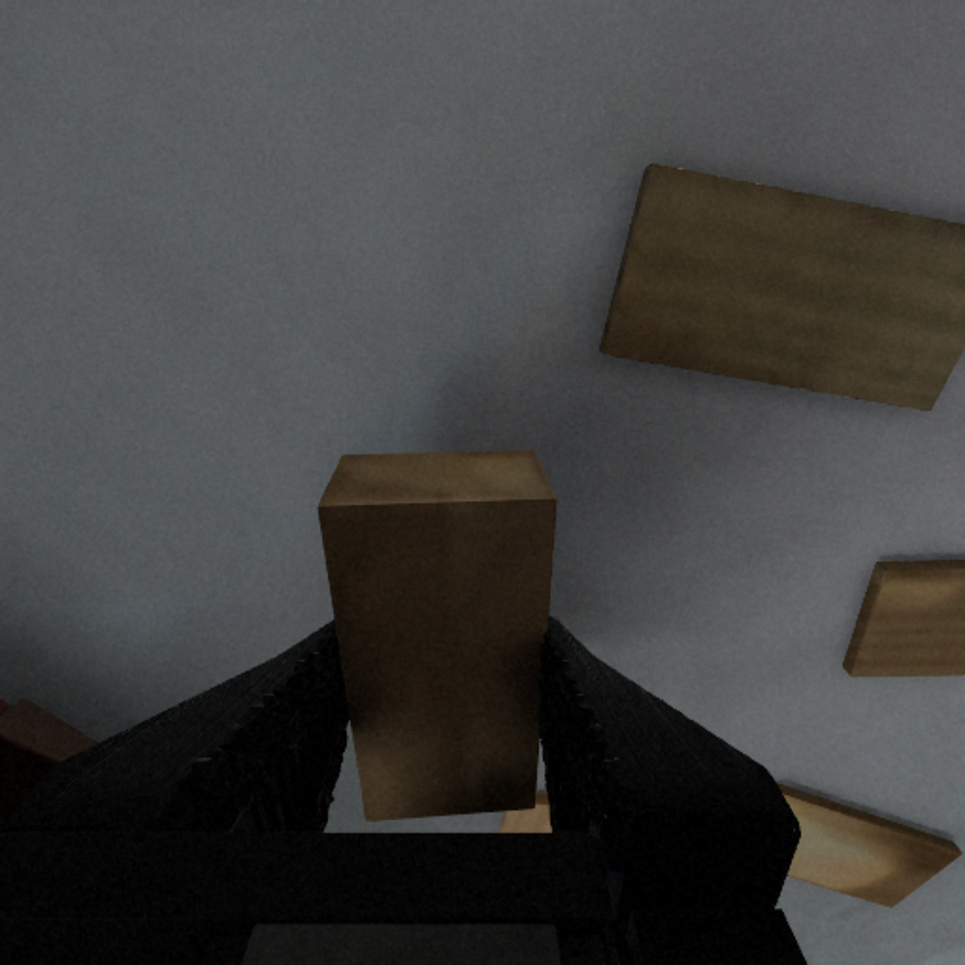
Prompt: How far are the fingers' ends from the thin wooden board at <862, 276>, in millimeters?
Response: 145

